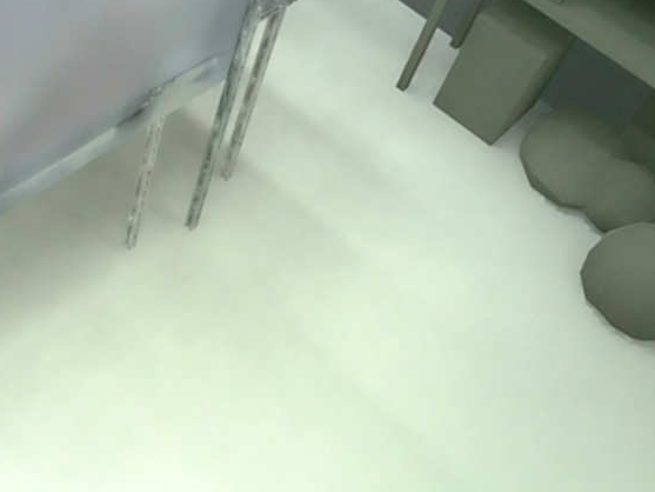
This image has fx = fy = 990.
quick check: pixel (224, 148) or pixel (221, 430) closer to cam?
pixel (221, 430)
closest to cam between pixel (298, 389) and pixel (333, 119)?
pixel (298, 389)
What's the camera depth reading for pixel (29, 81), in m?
1.87 meters
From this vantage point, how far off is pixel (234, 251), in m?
3.05 meters
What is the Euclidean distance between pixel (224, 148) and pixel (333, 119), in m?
0.45 meters
